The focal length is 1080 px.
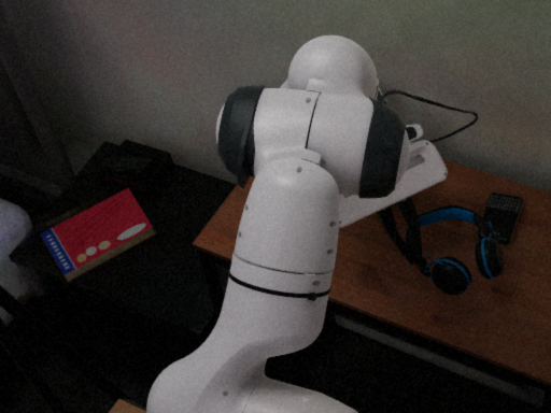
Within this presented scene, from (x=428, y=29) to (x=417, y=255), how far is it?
379mm

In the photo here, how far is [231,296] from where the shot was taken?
115.7 cm

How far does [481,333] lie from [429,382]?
843mm

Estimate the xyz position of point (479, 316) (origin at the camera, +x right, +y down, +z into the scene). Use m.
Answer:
(0.323, 0.175, 1.718)

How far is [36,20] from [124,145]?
0.339 meters

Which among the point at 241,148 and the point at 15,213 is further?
the point at 15,213

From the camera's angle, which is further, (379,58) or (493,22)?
(379,58)

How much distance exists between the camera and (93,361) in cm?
269.0

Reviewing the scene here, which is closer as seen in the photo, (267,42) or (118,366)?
(267,42)

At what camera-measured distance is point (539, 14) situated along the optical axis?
5.376 ft

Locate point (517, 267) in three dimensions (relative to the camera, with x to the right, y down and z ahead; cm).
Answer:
(39.4, 9.9, 177.0)

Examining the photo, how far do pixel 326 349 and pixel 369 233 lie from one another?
811 mm

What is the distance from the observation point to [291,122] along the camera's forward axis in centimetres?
118.5

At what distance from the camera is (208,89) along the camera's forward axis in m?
2.254

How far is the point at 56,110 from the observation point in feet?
8.756

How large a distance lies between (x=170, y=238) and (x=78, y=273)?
207mm

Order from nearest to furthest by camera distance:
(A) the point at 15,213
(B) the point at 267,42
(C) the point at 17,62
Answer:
(B) the point at 267,42
(C) the point at 17,62
(A) the point at 15,213

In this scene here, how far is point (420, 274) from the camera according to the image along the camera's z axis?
5.867 feet

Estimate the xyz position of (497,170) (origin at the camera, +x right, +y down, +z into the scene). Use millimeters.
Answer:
(399, -65, 1949)

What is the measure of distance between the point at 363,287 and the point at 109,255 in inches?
27.75

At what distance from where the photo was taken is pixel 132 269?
2.269 meters

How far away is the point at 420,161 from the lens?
1.703 meters

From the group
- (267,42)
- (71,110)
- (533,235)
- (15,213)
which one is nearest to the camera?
(533,235)
